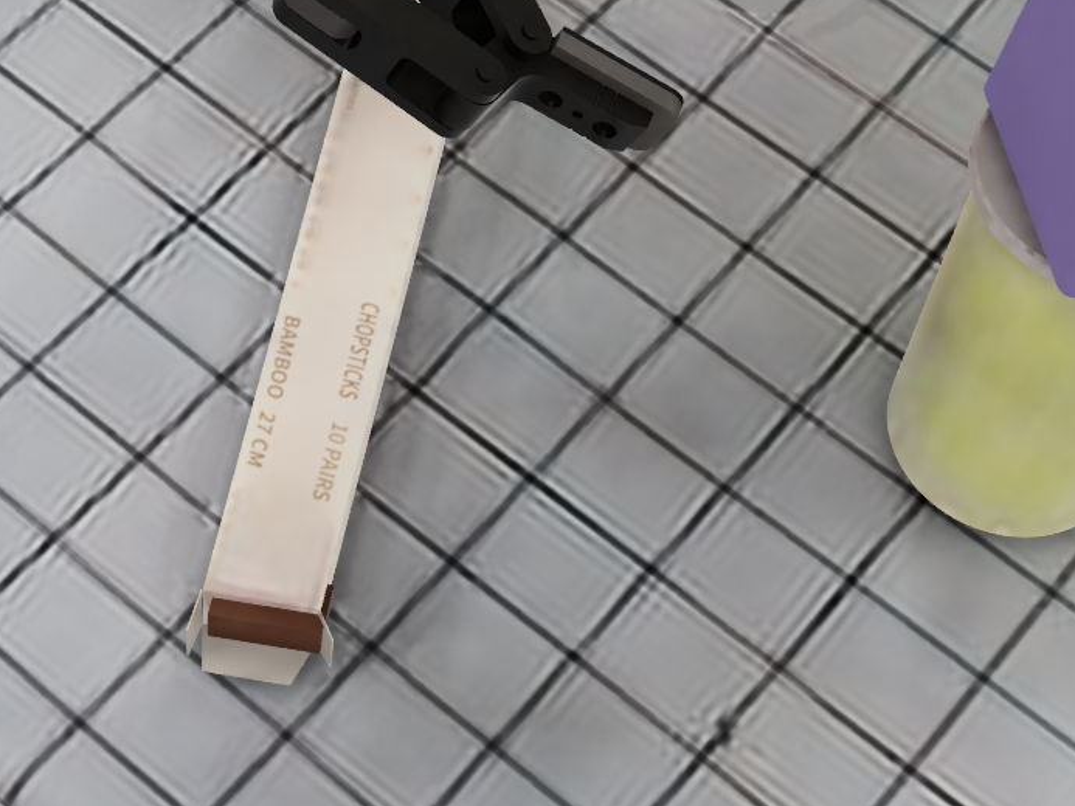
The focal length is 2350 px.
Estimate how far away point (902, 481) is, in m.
0.735
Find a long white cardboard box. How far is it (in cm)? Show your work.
Position in the image: (278, 588)
Edges: (263, 367), (378, 399)
Size in pixels = √((378 - 263)² + (399 - 367)²) = 119 px
Physical size ≈ 3.7 cm
Distance from the camera = focal length · physical size / size in pixels = 2350 · 3.7 / 119 = 73.1 cm
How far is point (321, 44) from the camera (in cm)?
59.2
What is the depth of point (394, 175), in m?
0.753
